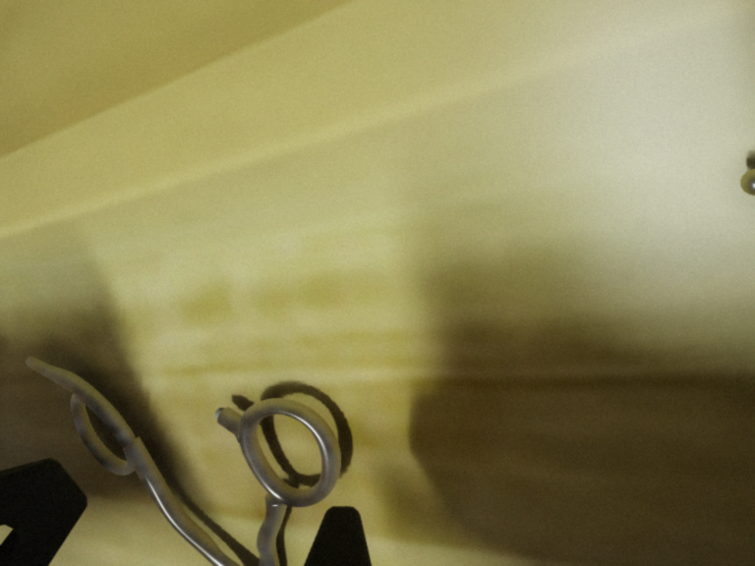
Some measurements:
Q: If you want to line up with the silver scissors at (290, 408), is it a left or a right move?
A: left
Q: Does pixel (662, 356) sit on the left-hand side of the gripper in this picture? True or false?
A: false
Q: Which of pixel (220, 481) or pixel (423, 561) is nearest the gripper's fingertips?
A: pixel (423, 561)
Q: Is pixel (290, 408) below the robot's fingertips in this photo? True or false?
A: false
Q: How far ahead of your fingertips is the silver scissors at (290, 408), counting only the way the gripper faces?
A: around 0.029 m
